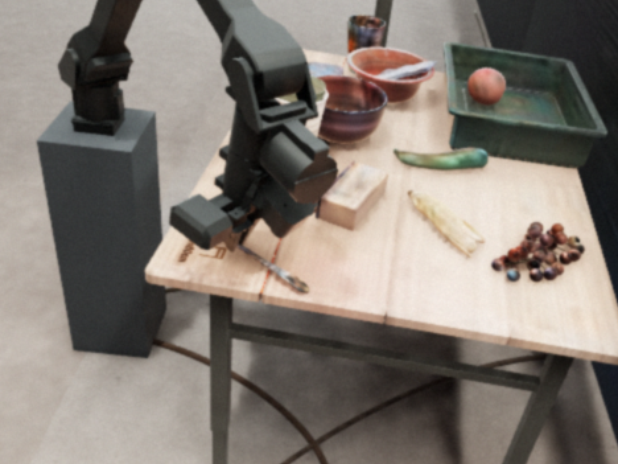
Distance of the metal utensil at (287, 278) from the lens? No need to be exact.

I'd estimate 82 cm.

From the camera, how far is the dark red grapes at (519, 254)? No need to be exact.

Around 86 cm.

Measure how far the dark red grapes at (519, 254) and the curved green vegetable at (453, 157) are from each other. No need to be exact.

Estimated: 26 cm.

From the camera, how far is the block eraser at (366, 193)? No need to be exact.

Its depth is about 94 cm.

